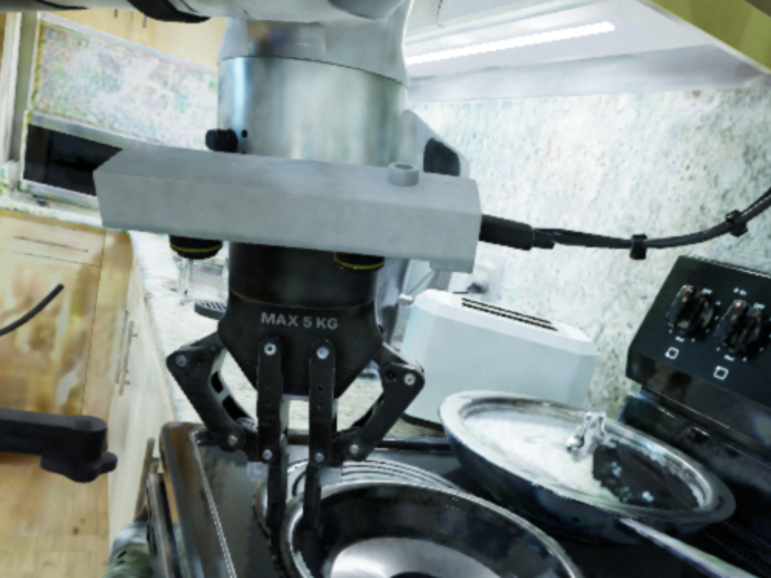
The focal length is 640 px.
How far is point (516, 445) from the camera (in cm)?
63.3
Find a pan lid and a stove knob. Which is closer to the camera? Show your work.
Pan lid: pixel (651, 489), depth ≈ 61.4 cm
Stove knob: pixel (743, 325), depth ≈ 69.5 cm
Comparison: 61.4 < 69.5
Closer: pan lid
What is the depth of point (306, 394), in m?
0.330
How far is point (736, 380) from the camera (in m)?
0.703
